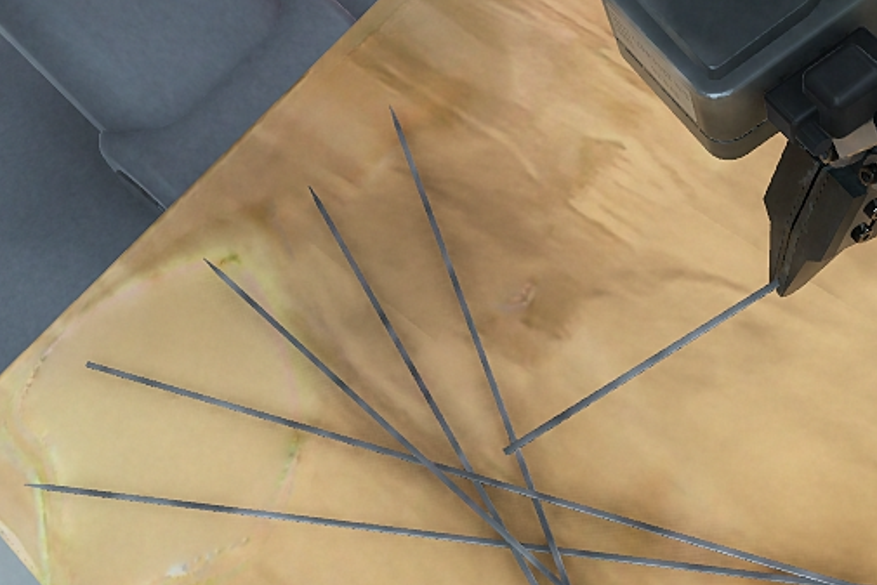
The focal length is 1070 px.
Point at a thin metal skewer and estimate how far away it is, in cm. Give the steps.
Location: (551, 422)
Endpoints: (504, 453), (777, 282)
Size in the image = √((777 − 504)² + (453 − 282)²) = 322 px
Actual size ≈ 9.7 cm
Distance from the camera = focal length × actual size / size in the image = 1070 × 9.7 / 322 = 32.2 cm
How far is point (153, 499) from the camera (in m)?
0.424
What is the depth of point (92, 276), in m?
0.819
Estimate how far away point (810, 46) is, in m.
0.189
